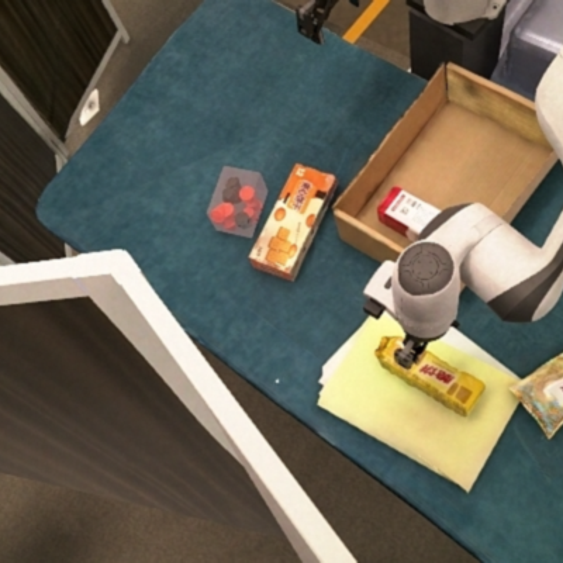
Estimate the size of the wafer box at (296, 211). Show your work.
Actual span ≈ 22.3 cm
Edge pixels: (269, 272), (316, 170)
Apparent span = sqrt((316 - 269)^2 + (272 - 170)^2) = 112 px
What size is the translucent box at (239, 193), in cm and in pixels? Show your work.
Actual span ≈ 13.1 cm
Edge pixels: (226, 231), (248, 170)
Apparent span = sqrt((248 - 226)^2 + (231 - 170)^2) = 65 px
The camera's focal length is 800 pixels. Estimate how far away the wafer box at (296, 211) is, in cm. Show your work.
Depth = focal length * actual span / apparent span = 800 * 22.3 / 112 = 159.3 cm
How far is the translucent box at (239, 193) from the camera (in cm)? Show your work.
Depth = focal length * actual span / apparent span = 800 * 13.1 / 65 = 161.2 cm
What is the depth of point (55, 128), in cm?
263.3
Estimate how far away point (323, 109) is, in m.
1.674
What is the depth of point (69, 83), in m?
2.619
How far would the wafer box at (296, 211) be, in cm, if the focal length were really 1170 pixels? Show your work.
Depth = focal length * actual span / apparent span = 1170 * 22.3 / 112 = 233.0 cm
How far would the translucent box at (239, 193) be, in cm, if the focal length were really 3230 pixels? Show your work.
Depth = focal length * actual span / apparent span = 3230 * 13.1 / 65 = 651.0 cm
